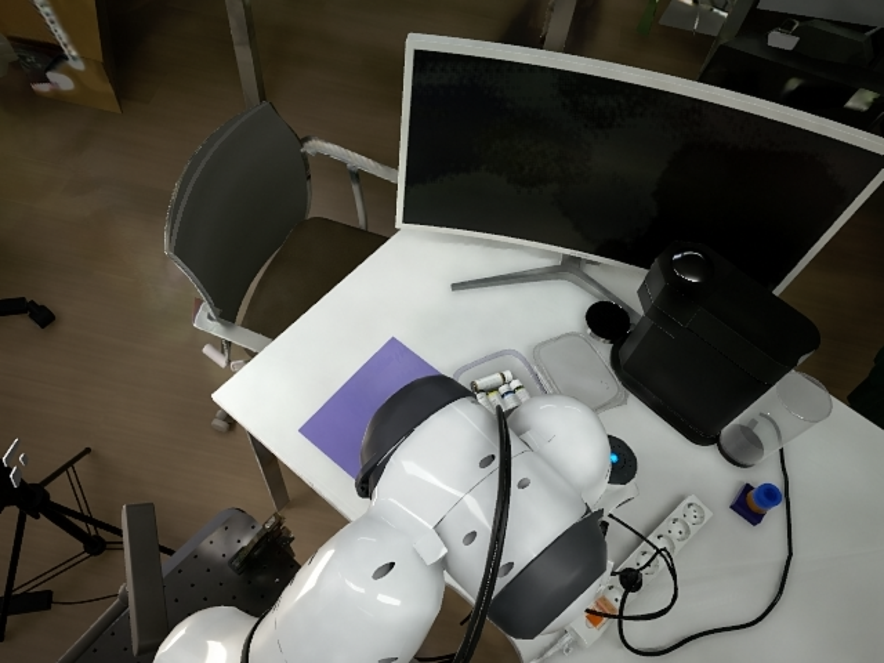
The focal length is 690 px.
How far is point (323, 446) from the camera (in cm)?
122.1
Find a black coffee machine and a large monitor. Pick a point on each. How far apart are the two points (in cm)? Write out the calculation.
Black coffee machine: pixel (691, 316), depth ≈ 111.6 cm
Large monitor: pixel (728, 166), depth ≈ 108.9 cm
Difference in the image plane ≈ 24.0 cm
Depth difference = 111.6 - 108.9 = 2.7 cm
Straight-line distance = sqrt(difference in the image plane^2 + depth difference^2) = sqrt(24.0^2 + 2.7^2) = 24.2 cm
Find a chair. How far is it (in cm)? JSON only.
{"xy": [228, 229], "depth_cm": 147.3}
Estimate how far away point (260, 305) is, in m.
1.62
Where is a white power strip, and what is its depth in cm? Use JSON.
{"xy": [689, 520], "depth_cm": 119.6}
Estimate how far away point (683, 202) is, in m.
1.18
